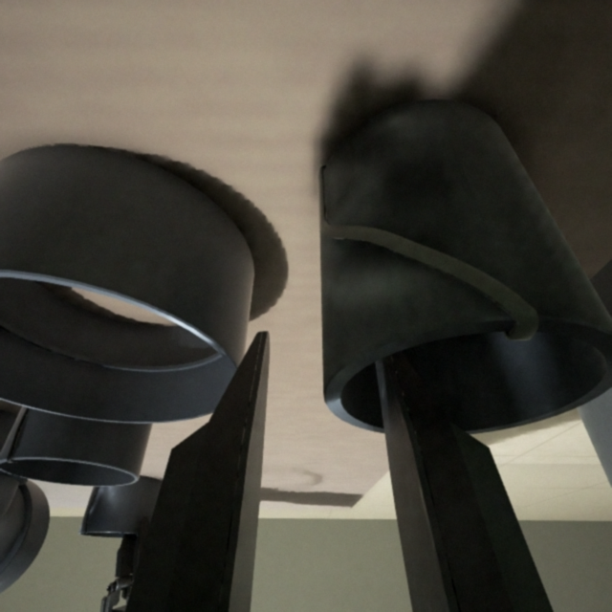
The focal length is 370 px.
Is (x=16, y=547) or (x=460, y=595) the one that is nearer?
(x=460, y=595)

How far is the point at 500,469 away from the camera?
3.573ft

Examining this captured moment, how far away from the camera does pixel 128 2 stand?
83 millimetres

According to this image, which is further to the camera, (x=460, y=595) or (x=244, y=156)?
(x=244, y=156)

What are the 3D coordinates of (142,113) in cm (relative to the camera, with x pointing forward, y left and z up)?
(10.3, 4.6, 5.4)

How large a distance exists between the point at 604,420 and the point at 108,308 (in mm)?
376

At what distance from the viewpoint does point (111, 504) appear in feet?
1.497

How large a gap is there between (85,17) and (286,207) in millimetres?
70

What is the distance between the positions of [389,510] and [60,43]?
2.048 metres

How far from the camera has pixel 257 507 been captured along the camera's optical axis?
0.069 metres

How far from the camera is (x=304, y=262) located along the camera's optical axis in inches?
5.98

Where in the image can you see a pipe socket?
(508,347)

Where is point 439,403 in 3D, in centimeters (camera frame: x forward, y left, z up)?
(10.8, -3.9, -2.8)

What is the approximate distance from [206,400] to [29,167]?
10.1cm

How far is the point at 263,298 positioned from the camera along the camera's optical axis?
0.565ft

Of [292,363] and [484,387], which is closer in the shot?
[484,387]

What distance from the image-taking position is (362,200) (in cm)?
8.7

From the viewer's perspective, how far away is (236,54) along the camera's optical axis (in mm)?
91
